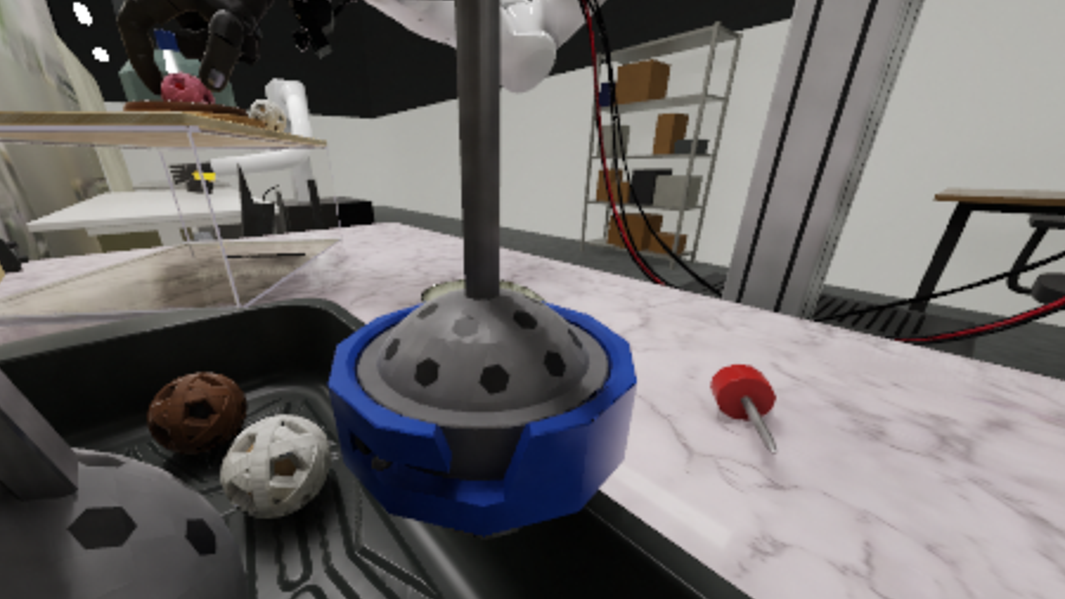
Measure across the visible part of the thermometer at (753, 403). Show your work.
Real size ≈ 2.7 cm
Edge pixels: (740, 419), (770, 383)
Size in the image = √((770 − 740)² + (419 − 383)²) = 47 px
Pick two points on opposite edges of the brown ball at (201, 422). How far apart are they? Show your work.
Real size ≈ 4.1 cm
Edge pixels: (179, 378), (215, 449)
Size in the image = √((215 − 179)² + (449 − 378)²) = 80 px
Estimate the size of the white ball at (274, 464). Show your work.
Real size ≈ 4.1 cm
Edge pixels: (241, 431), (309, 499)
Size in the image = √((309 − 241)² + (499 − 431)²) = 96 px
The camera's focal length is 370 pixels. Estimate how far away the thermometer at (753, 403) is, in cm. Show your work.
Distance from the camera = focal length × real size / size in the image = 370 × 2.7 / 47 = 21.3 cm
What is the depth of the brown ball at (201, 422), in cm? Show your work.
Distance from the camera = focal length × real size / size in the image = 370 × 4.1 / 80 = 19.0 cm
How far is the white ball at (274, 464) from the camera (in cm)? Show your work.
Distance from the camera = focal length × real size / size in the image = 370 × 4.1 / 96 = 15.8 cm
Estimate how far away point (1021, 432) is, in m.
0.216
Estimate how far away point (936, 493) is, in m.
0.177
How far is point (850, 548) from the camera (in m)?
0.152
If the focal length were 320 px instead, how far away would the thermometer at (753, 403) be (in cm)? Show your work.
Distance from the camera = focal length × real size / size in the image = 320 × 2.7 / 47 = 18.4 cm
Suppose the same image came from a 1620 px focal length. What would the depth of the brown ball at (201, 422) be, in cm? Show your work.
Distance from the camera = focal length × real size / size in the image = 1620 × 4.1 / 80 = 83.0 cm
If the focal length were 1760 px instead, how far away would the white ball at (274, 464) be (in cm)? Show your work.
Distance from the camera = focal length × real size / size in the image = 1760 × 4.1 / 96 = 75.2 cm
